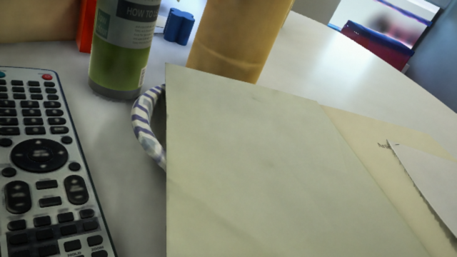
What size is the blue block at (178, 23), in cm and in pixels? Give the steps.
True size ≈ 4.6 cm
Edge pixels: (173, 42), (183, 11)
Size in pixels = √((183 − 173)² + (42 − 11)²) = 33 px
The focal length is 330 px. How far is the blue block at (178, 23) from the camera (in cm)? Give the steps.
Distance = focal length × true size / size in pixels = 330 × 4.6 / 33 = 46.0 cm
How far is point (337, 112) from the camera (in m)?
0.383
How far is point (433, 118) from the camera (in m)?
0.690
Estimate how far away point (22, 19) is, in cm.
31.5
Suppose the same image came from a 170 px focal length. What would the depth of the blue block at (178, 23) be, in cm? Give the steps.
Distance = focal length × true size / size in pixels = 170 × 4.6 / 33 = 23.7 cm
